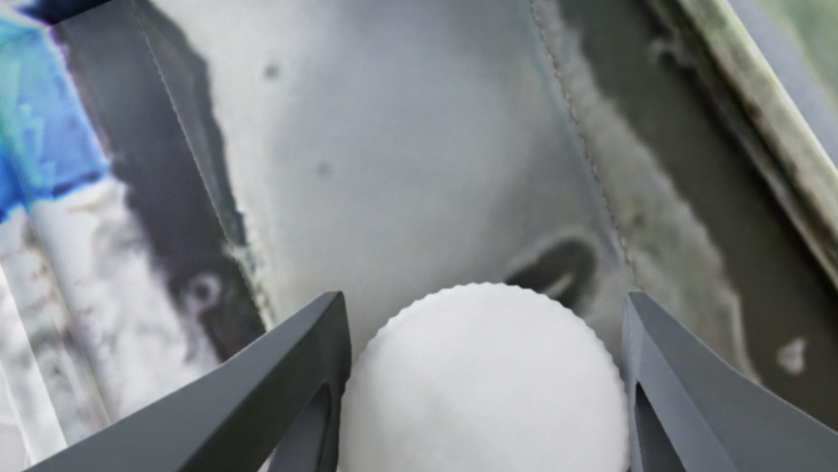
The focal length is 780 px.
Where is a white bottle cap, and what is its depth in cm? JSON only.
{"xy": [451, 438], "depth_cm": 12.0}
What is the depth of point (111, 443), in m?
0.07
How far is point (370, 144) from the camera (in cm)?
16.9
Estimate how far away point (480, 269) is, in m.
0.16
